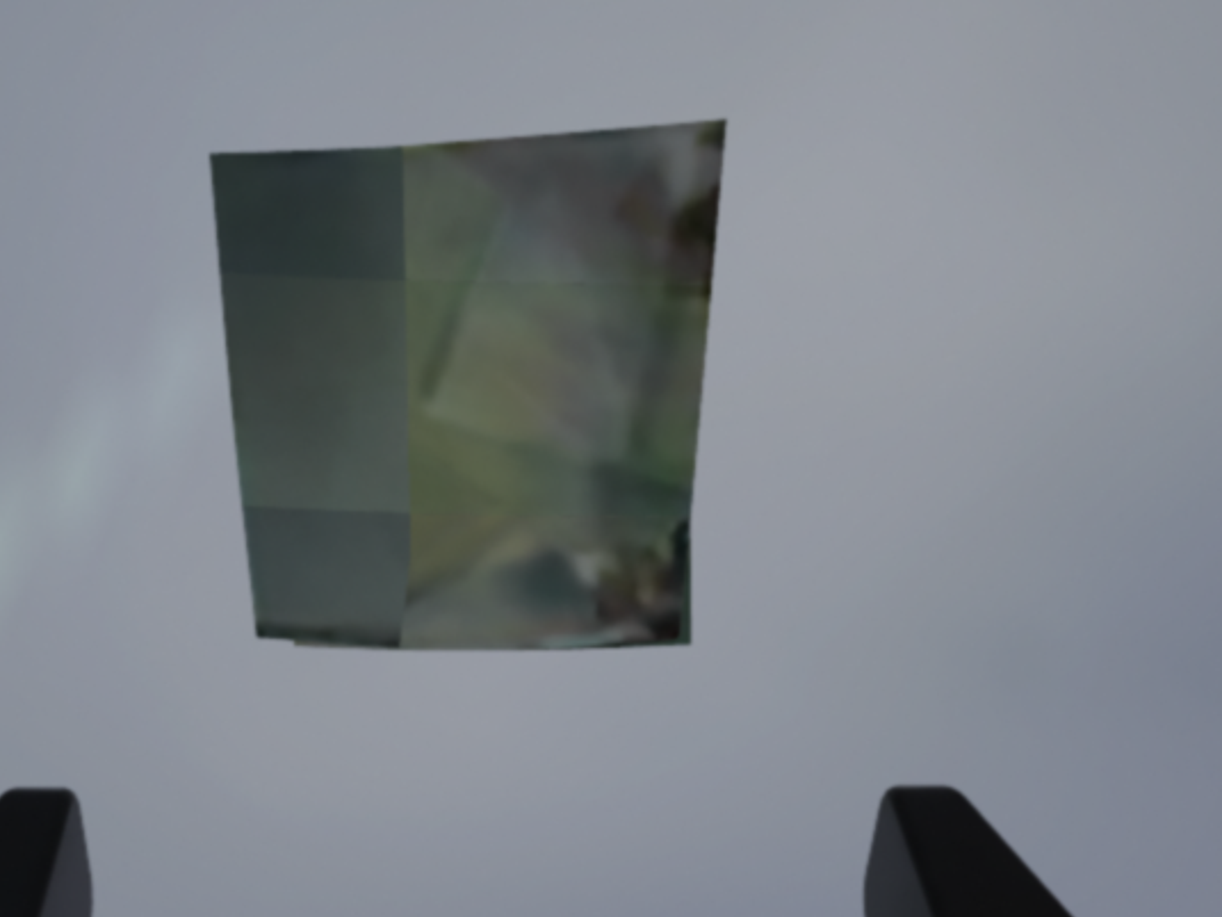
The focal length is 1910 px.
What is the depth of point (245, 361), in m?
0.146
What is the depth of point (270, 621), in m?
0.159
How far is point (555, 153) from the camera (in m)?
0.137
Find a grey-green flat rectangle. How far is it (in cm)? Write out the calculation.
Position in the image: (552, 368)
Opposite edges: (232, 413), (701, 382)
Size in pixels = sqrt((701 - 232)**2 + (413 - 382)**2) = 470 px
Physical size ~ 3.6 cm
Distance = focal length * physical size / size in pixels = 1910 * 3.6 / 470 = 14.6 cm
